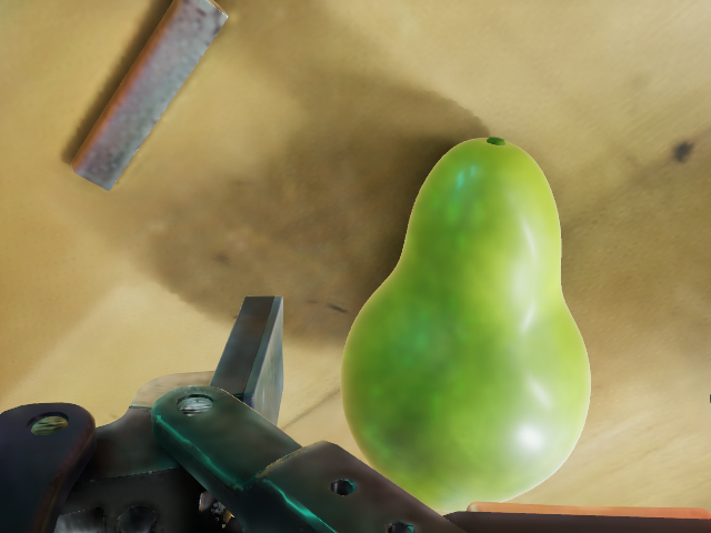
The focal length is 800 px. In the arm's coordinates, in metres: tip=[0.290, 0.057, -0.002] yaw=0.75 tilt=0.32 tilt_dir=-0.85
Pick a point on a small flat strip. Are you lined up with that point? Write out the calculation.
Small flat strip: at (154, 91)
Where the gripper would land: (485, 283)
Offset right in the image ~ -0.076 m
Offset up in the image ~ 0.026 m
Image right, in the arm's axes = (cos(yaw), sin(yaw)) = (cos(0.75), sin(0.75)) = (0.732, 0.682)
Image up, in the arm's axes = (-sin(yaw), cos(yaw)) = (-0.682, 0.732)
Move = offset right * image right + offset up * image up = -0.076 * (0.732, 0.682) + 0.026 * (-0.682, 0.732) = (-0.073, -0.033) m
Goal = tip + move = (0.290, 0.057) + (-0.073, -0.033) = (0.217, 0.024) m
Distance to move = sqrt((-0.073)**2 + (-0.033)**2) = 0.080 m
Lined up (within 0.02 m)? 0.080 >= 0.02, so no
